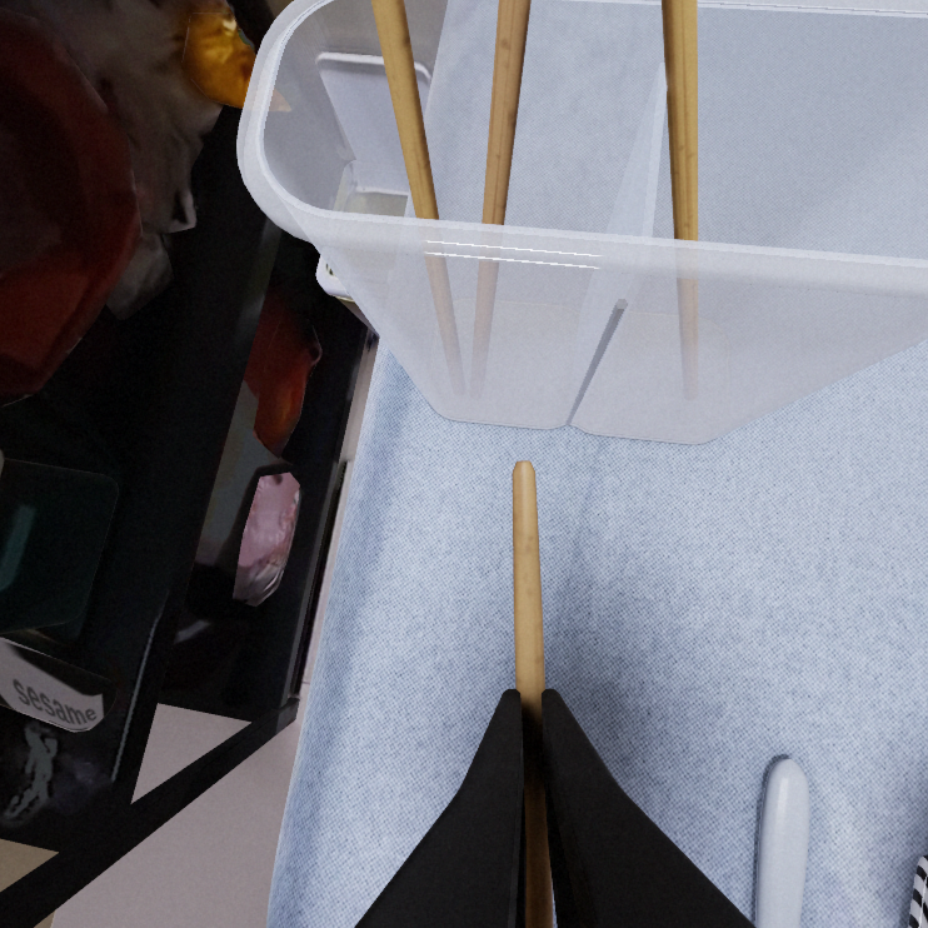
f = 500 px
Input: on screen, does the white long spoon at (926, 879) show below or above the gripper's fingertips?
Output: below
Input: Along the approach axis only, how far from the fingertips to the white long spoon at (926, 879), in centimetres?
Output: approx. 6.0 cm
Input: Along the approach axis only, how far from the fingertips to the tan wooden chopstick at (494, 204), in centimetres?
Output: approx. 6.7 cm
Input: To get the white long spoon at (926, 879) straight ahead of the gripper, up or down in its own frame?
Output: down
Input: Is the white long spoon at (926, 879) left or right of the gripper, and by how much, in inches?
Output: right by 6.2 in
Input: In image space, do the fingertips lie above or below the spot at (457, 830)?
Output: above
